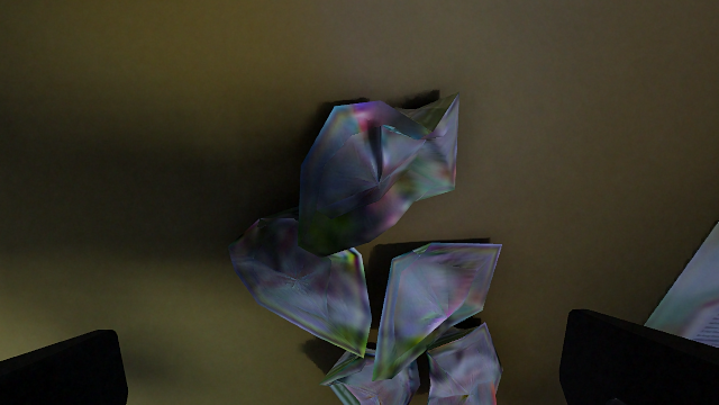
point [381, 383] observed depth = 0.216 metres
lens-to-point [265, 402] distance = 0.252 metres
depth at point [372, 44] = 0.128 metres
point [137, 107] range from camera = 0.142 metres
